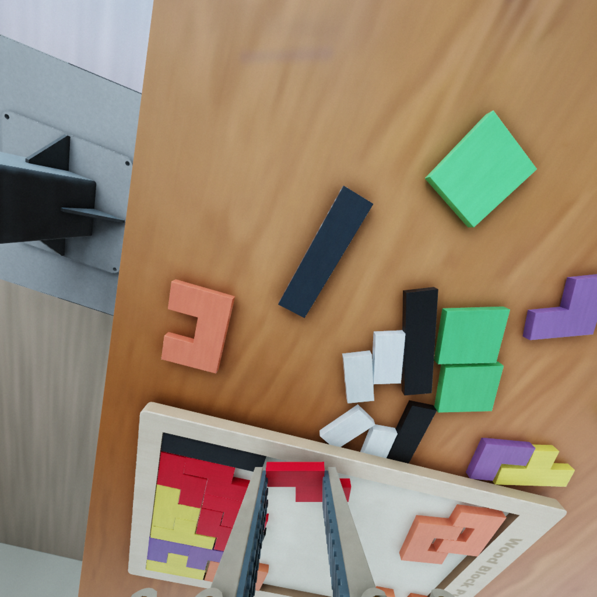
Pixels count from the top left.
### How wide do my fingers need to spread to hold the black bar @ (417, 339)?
0.6 in

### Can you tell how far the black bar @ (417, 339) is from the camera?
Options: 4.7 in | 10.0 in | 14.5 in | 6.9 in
4.7 in

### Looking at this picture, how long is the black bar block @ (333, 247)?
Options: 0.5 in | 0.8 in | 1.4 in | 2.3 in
2.3 in

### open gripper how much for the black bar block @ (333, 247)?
0.6 in

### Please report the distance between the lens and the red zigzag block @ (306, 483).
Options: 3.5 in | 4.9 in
4.9 in

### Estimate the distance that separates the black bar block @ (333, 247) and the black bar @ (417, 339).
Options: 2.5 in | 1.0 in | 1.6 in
2.5 in

